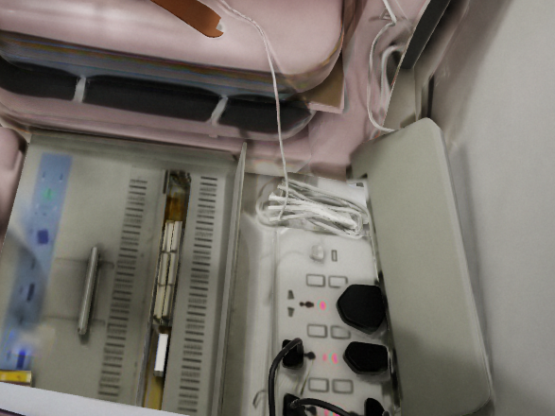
The range from the camera to the black adapter located at [371, 364] is 77.2 cm.
In this image, the depth of the grey flat lid located at [436, 268] is roughly 73.8 cm.
The distance between the lens and the surface at [505, 349] is 66.4 cm.
The distance of the surface at [190, 60] from the grey flat lid located at [436, 268] is about 31.9 cm.
The surface at [190, 60] sits 72.3 cm from the camera.
The picture puts the brown strap watch located at [204, 18] at a depth of 71.4 cm.
